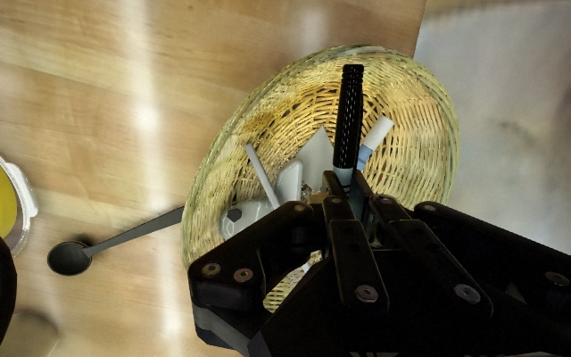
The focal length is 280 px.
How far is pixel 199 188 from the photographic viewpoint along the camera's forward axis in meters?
0.187

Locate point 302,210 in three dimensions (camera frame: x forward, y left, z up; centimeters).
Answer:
(11.6, -0.7, -1.3)

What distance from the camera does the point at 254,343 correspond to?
6.9 centimetres

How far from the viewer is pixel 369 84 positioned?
0.202 m

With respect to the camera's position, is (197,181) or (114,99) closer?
(197,181)

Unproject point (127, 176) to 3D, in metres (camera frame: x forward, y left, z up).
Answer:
(0.251, 0.144, 0.002)

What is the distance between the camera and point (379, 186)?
0.246 metres

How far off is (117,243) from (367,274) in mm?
263

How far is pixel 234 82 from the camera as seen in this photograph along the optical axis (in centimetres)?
22.2

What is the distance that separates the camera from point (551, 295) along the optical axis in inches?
3.10

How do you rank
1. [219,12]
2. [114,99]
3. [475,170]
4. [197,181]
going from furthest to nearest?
1. [475,170]
2. [114,99]
3. [219,12]
4. [197,181]

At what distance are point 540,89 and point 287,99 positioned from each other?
205 mm

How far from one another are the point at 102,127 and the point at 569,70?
38.2 centimetres

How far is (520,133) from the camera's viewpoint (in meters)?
0.236

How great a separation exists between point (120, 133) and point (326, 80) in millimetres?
178

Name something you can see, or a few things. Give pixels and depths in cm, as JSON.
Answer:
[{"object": "black spoon", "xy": [74, 262], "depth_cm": 27.6}]

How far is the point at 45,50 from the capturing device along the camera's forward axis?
214 millimetres

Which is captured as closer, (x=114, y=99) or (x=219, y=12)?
(x=219, y=12)
